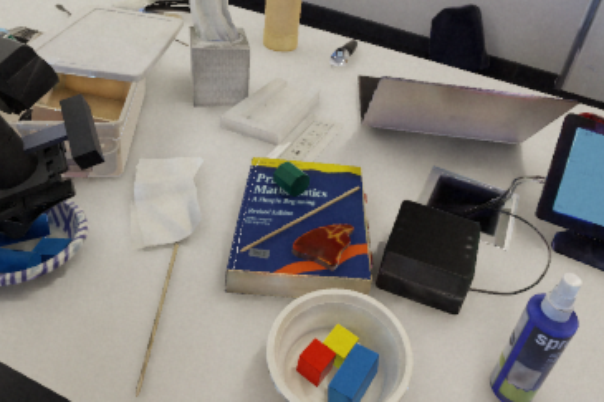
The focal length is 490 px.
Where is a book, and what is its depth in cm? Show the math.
Pixel: (262, 210)
Endpoints: (236, 224), (368, 236)
Size in pixels = √((368 - 236)² + (236 - 224)²) = 133 px
Physical size ≈ 18.3 cm
Distance = focal length · physical size / size in pixels = 490 · 18.3 / 133 = 67.4 cm
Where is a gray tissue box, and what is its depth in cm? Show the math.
Pixel: (227, 81)
Endpoints: (190, 40), (246, 38)
Size in pixels = √((246 - 190)² + (40 - 38)²) = 56 px
Physical size ≈ 10.9 cm
Distance = focal length · physical size / size in pixels = 490 · 10.9 / 56 = 95.4 cm
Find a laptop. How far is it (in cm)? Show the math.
Pixel: (460, 119)
Endpoints: (359, 99), (552, 122)
Size in pixels = √((552 - 359)² + (122 - 99)²) = 194 px
Physical size ≈ 40.2 cm
Distance = focal length · physical size / size in pixels = 490 · 40.2 / 194 = 101.5 cm
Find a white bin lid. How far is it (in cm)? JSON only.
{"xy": [123, 50], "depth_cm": 88.6}
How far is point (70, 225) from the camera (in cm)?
65.4
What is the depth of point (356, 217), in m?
0.71
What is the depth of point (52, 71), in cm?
53.0
